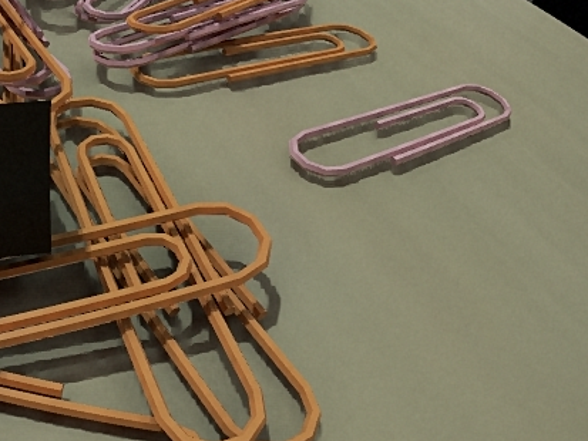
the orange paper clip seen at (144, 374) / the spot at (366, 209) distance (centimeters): 3.7
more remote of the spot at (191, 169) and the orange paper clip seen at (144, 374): spot at (191, 169)
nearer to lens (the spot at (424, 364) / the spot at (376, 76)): spot at (424, 364)
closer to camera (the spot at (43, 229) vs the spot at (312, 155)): spot at (43, 229)
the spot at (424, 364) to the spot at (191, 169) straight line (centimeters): 3.4
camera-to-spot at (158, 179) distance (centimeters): 6.3
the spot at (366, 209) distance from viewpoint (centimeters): 7.5
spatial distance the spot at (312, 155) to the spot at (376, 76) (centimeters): 2.9
